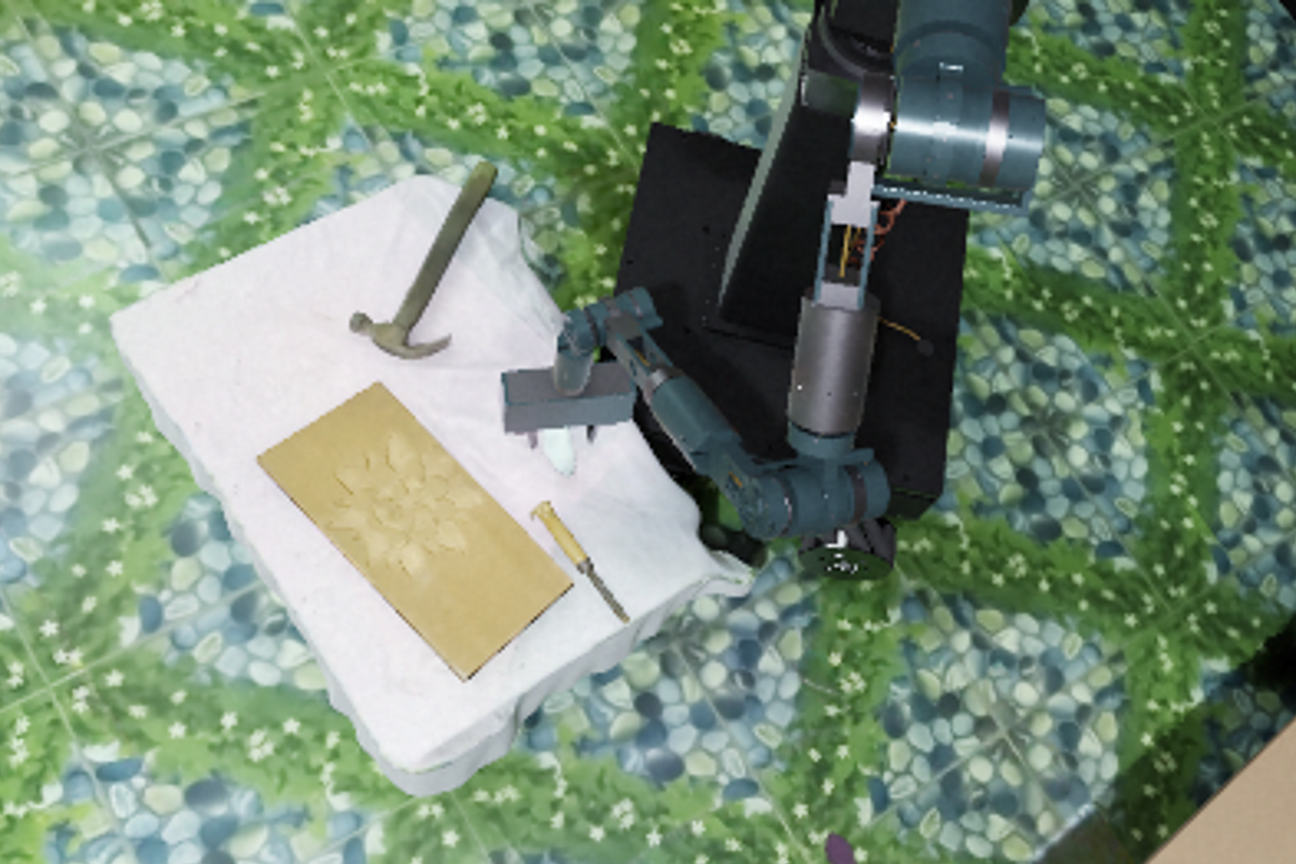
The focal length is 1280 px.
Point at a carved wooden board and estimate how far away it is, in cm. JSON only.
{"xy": [394, 469], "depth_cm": 155.5}
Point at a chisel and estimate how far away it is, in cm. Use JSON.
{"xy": [545, 509], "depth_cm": 157.7}
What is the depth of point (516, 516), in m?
1.591
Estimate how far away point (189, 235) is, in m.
2.110
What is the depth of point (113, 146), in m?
2.134
